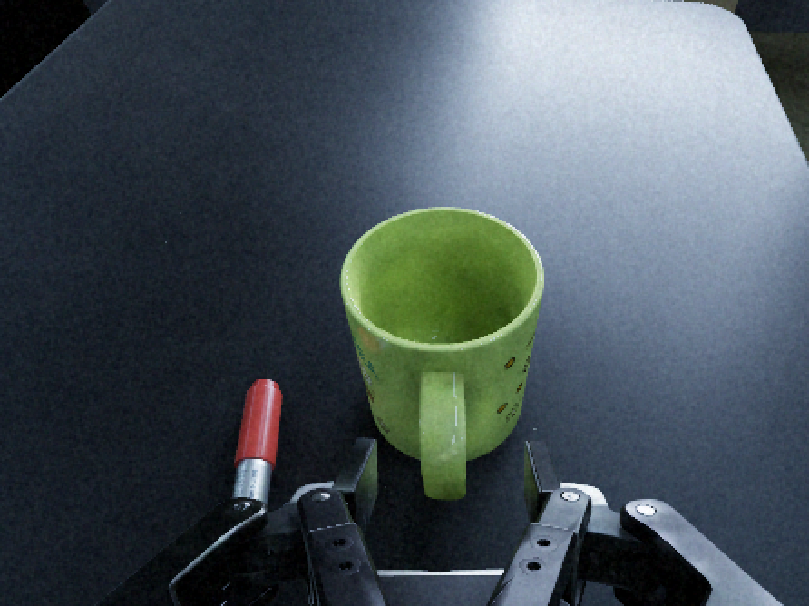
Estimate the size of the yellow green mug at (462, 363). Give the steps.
Actual span ≈ 12.2 cm
Edges: (423, 209), (486, 453)
Span in pixels = √((486 − 423)² + (453 − 209)²) = 252 px
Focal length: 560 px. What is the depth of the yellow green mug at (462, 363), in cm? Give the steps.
Distance = focal length × actual span / span in pixels = 560 × 12.2 / 252 = 27.1 cm
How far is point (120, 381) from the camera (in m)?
0.32
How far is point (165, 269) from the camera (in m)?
0.37
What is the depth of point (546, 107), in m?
0.49
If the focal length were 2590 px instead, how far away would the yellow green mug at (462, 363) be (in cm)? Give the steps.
Distance = focal length × actual span / span in pixels = 2590 × 12.2 / 252 = 125.4 cm
